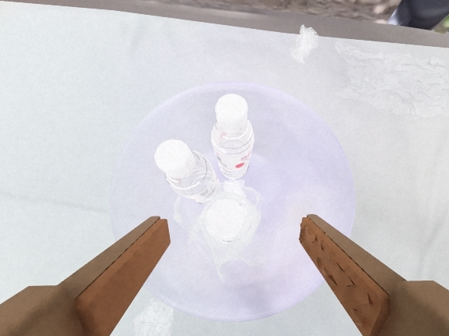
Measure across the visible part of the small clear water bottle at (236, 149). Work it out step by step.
True span: about 5.1 cm
Opposite edges: (214, 150), (251, 149)
Apparent span = sqrt((251 - 214)^2 + (150 - 149)^2) = 37 px
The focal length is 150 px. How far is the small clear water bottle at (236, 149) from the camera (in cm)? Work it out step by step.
Depth = focal length * true span / apparent span = 150 * 5.1 / 37 = 20.7 cm
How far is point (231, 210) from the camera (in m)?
0.125
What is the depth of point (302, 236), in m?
0.061
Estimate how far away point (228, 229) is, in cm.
12.2
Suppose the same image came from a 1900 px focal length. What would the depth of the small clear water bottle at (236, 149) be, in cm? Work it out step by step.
Depth = focal length * true span / apparent span = 1900 * 5.1 / 37 = 261.9 cm
